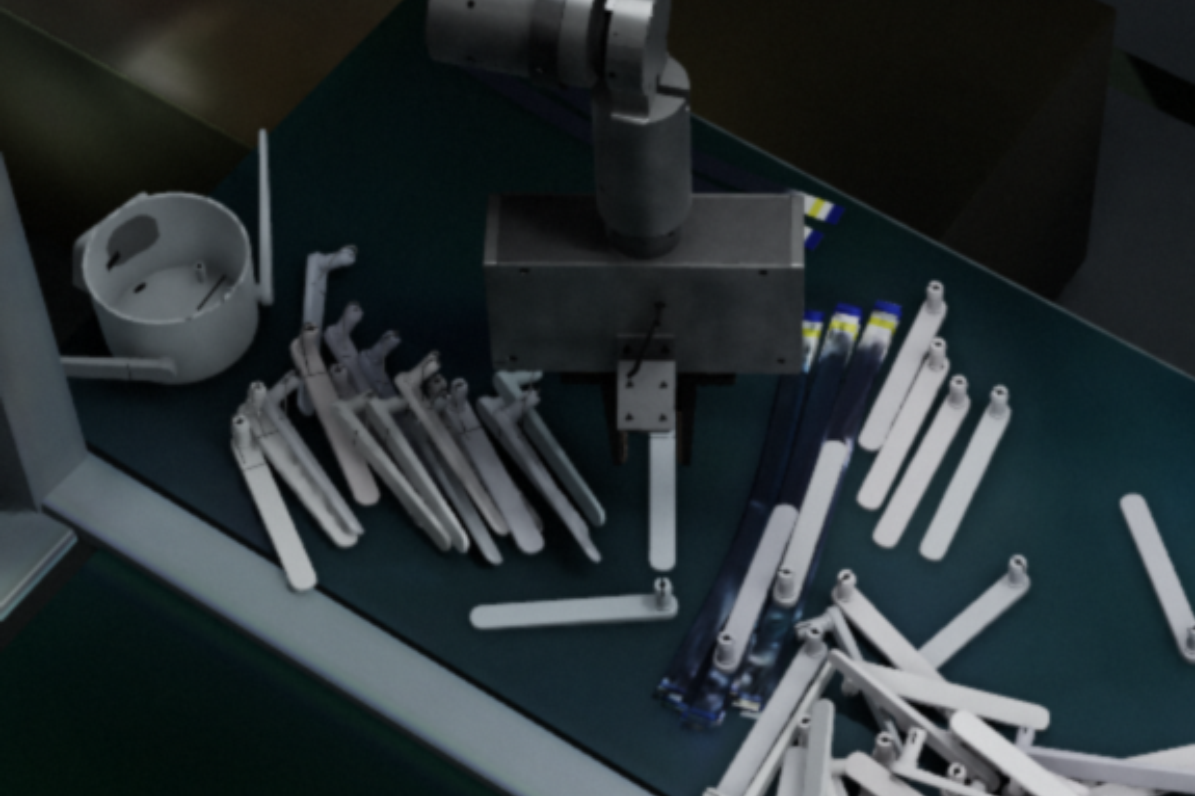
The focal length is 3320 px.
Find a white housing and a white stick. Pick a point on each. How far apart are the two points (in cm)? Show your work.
White housing: pixel (175, 258), depth ≈ 180.8 cm
White stick: pixel (364, 479), depth ≈ 172.7 cm
Gap in the image plane ≈ 16.3 cm
Depth gap = 180.8 − 172.7 = 8.1 cm
Straight-line distance = √(gap in the image plane² + depth gap²) = √(16.3² + 8.1²) = 18.2 cm
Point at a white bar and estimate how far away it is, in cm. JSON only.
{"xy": [666, 447], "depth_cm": 174.2}
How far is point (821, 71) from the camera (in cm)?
240.6
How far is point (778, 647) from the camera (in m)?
1.67
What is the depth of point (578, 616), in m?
1.68
